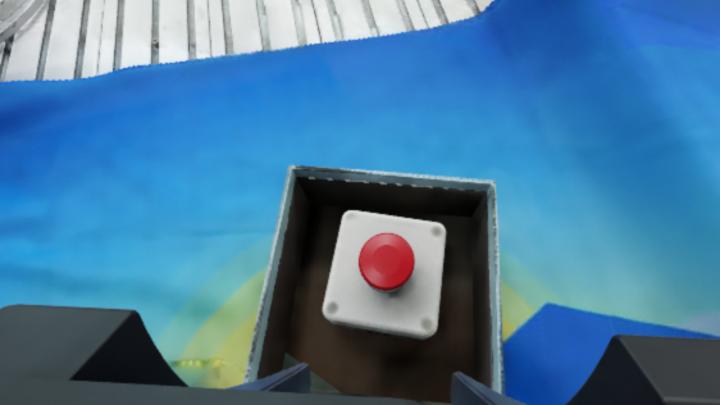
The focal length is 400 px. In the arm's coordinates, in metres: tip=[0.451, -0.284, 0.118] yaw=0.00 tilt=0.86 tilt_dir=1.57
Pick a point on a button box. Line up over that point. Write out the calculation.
Button box: at (369, 247)
Where the gripper would land: (382, 369)
Offset right in the image ≈ -0.010 m
Offset up in the image ≈ 0.065 m
Image right, in the arm's axes = (cos(yaw), sin(yaw)) = (cos(0.00), sin(0.00)) = (1.000, 0.000)
Image up, in the arm's axes = (-sin(yaw), cos(yaw)) = (0.000, 1.000)
Move = offset right × image right + offset up × image up = -0.010 × (1.000, 0.000) + 0.065 × (0.000, 1.000) = (-0.010, 0.065) m
Goal = tip + move = (0.451, -0.284) + (-0.010, 0.065) = (0.441, -0.219) m
Distance to move = √((-0.010)² + 0.065²) = 0.066 m
Already lined up (within 0.02 m)? 0.066 ≥ 0.02, so no
